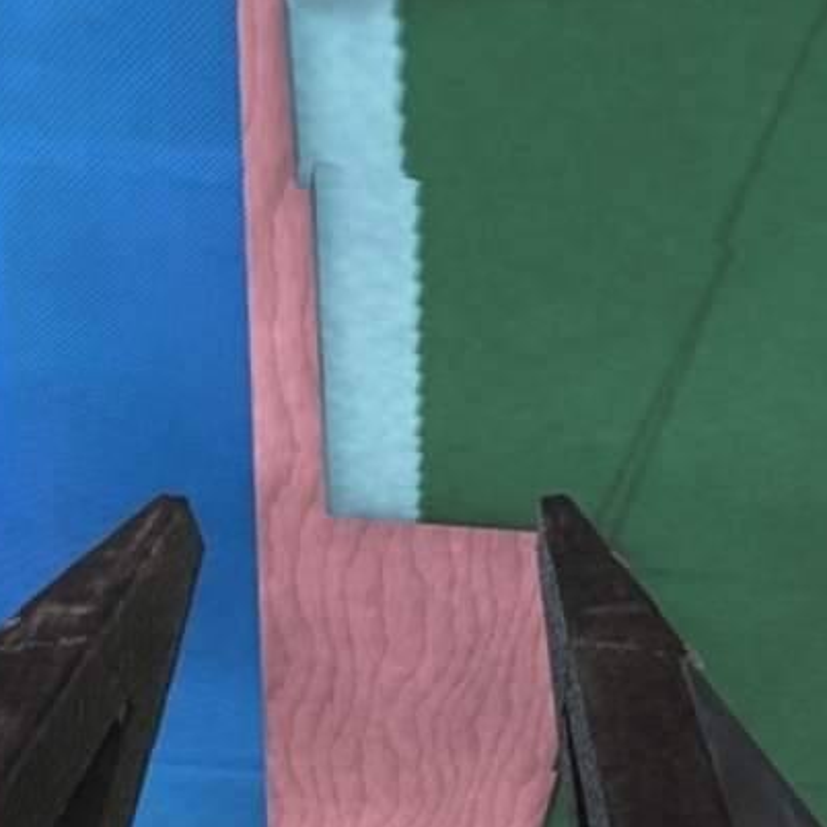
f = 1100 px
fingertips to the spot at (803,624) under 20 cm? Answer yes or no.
Yes.
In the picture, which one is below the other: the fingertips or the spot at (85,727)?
The spot at (85,727).
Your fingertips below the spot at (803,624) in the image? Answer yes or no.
No.
